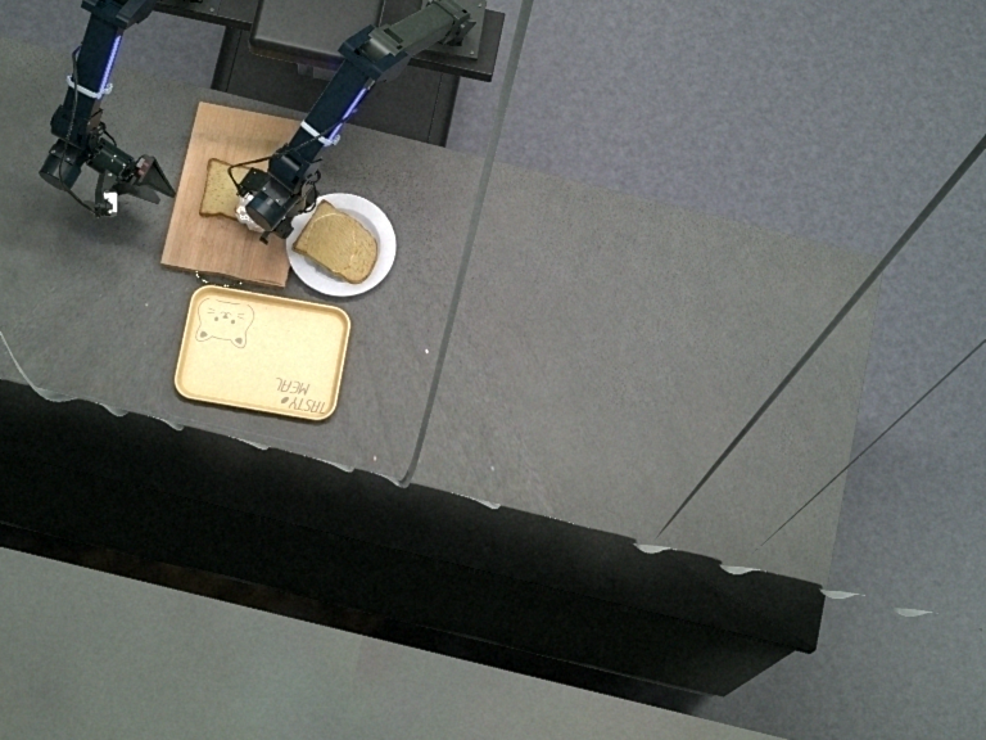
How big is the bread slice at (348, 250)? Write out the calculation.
True size ≈ 15.0 cm
Edge pixels: (306, 223), (374, 267)
Apparent size = √((374 − 306)² + (267 − 223)²) = 81 px
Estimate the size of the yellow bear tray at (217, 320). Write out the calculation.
True size ≈ 29.5 cm
Edge pixels: (182, 338), (342, 366)
Apparent size = √((342 − 182)² + (366 − 338)²) = 162 px
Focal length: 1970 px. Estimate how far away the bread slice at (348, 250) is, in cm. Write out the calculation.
Depth = focal length × true size / apparent size = 1970 × 15.0 / 81 = 364.8 cm
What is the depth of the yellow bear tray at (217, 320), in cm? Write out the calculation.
Depth = focal length × true size / apparent size = 1970 × 29.5 / 162 = 358.7 cm
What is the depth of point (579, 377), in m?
3.659
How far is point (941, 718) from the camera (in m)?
4.353
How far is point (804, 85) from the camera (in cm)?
477.5
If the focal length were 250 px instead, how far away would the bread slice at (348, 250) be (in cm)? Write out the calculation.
Depth = focal length × true size / apparent size = 250 × 15.0 / 81 = 46.3 cm
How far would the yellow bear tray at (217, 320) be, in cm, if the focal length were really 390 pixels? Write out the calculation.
Depth = focal length × true size / apparent size = 390 × 29.5 / 162 = 71.0 cm
